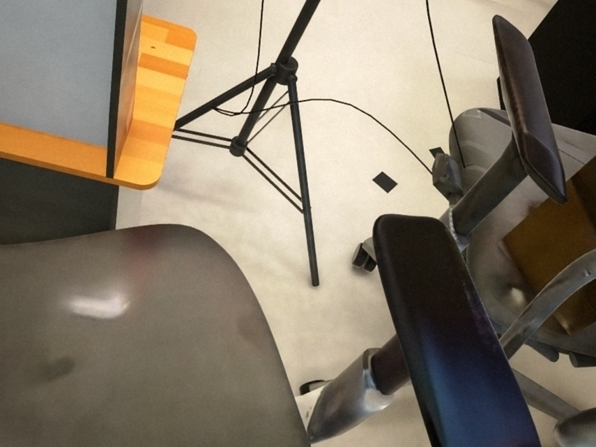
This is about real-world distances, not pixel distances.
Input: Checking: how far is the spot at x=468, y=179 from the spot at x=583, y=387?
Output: 0.79 metres
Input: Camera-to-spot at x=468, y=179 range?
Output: 1.00 metres
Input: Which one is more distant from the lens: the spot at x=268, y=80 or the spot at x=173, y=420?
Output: the spot at x=268, y=80
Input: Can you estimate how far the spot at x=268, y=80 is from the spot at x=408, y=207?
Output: 0.60 metres
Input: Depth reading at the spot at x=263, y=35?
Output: 1.79 metres
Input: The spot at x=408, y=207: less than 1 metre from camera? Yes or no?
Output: no
